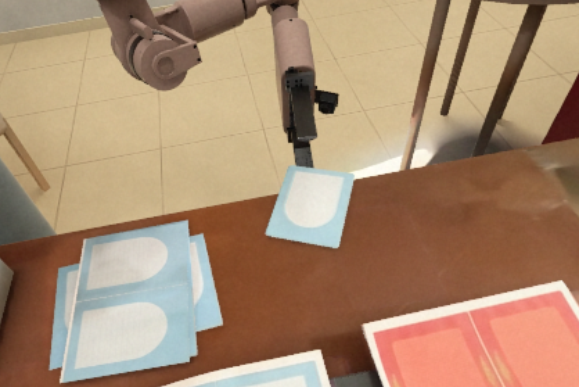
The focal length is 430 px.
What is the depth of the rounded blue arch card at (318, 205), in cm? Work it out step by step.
True size ≈ 9.8 cm
Edge pixels: (277, 197), (346, 212)
Apparent size = √((346 − 277)² + (212 − 197)²) = 71 px
Distance from the camera = focal length × true size ÷ apparent size = 430 × 9.8 ÷ 71 = 59.4 cm
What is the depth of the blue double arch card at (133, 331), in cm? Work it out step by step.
True size ≈ 13.6 cm
Edge pixels: (69, 342), (188, 322)
Apparent size = √((188 − 69)² + (342 − 322)²) = 121 px
Distance from the camera = focal length × true size ÷ apparent size = 430 × 13.6 ÷ 121 = 48.3 cm
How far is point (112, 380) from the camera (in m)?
0.455
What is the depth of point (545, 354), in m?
0.397
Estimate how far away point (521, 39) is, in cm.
107.8
